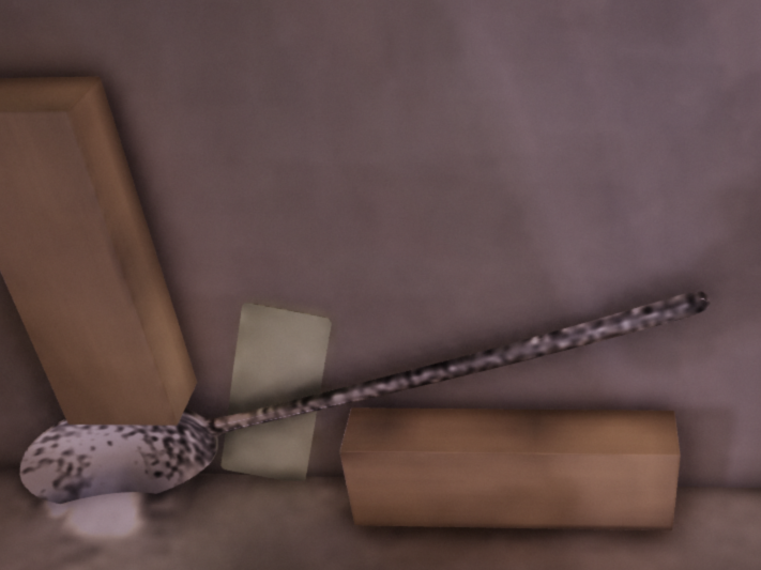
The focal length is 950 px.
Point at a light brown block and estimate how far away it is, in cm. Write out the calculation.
Pixel: (440, 480)
Opposite edges: (342, 467), (678, 470)
Span in the image = sqrt((678 - 342)^2 + (470 - 467)^2) = 336 px
Real span ≈ 7.5 cm
Depth = focal length * real span / span in the image = 950 * 7.5 / 336 = 21.2 cm
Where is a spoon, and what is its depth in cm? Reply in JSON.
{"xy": [162, 452], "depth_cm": 23.4}
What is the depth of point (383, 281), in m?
0.20
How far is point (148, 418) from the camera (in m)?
0.21
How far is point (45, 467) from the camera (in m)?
0.23
